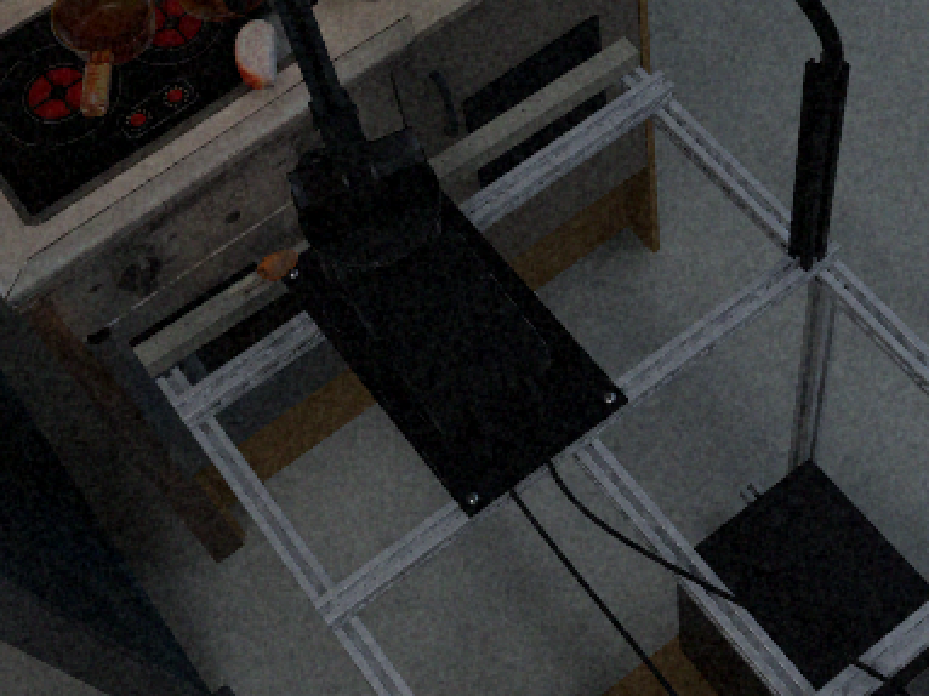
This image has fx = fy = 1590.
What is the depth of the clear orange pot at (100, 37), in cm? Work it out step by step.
Actual size ~ 7.2 cm
Edges: (61, 42), (149, 42)
Size in pixels = 149 - 61 = 88 px
Distance = focal length * actual size / size in pixels = 1590 * 7.2 / 88 = 130.1 cm
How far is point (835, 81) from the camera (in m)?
0.982
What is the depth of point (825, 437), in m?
1.819
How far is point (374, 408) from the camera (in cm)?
189.0
